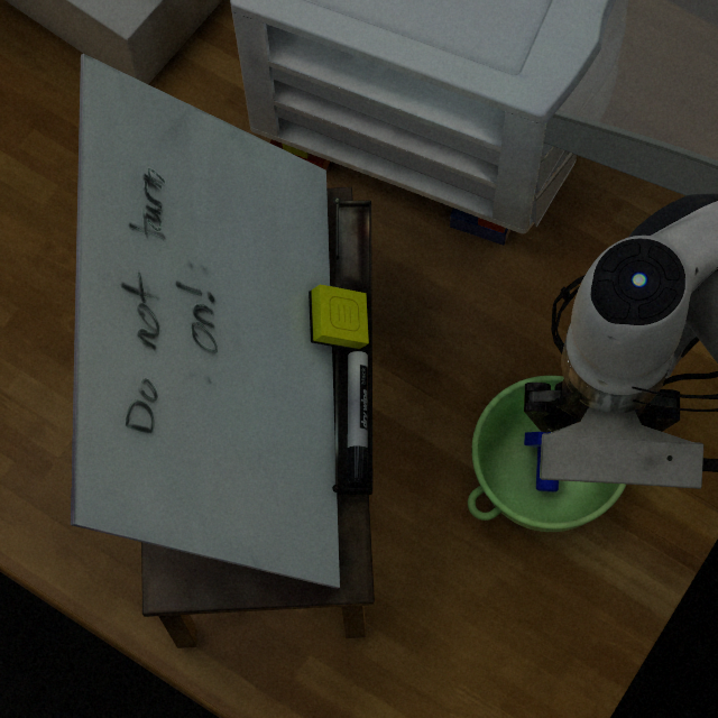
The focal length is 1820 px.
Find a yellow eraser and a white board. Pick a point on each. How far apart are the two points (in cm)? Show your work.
Yellow eraser: pixel (343, 309), depth ≈ 162.8 cm
White board: pixel (195, 415), depth ≈ 148.3 cm
Difference across the image ≈ 15.0 cm
Depth difference = 162.8 − 148.3 = 14.5 cm
Straight-line distance = √(difference across the image² + depth difference²) = √(15.0² + 14.5²) = 20.9 cm
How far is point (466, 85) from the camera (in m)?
1.618
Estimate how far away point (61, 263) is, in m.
1.903
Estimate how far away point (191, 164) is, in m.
1.561
